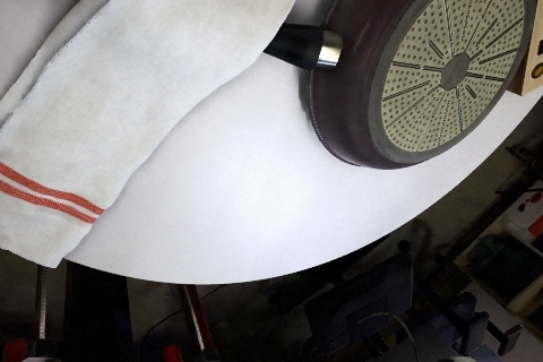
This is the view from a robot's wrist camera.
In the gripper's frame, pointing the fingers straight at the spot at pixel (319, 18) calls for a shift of 0.068 m right and 0.129 m up.
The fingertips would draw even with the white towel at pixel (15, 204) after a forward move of 0.264 m.
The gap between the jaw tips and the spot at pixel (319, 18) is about 0.367 m.
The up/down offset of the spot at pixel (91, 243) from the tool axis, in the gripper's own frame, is 0.123 m down.
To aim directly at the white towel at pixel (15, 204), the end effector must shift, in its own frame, down.
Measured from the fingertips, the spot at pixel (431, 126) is 0.421 m away.
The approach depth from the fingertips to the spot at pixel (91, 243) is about 0.317 m.
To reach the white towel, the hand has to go left.
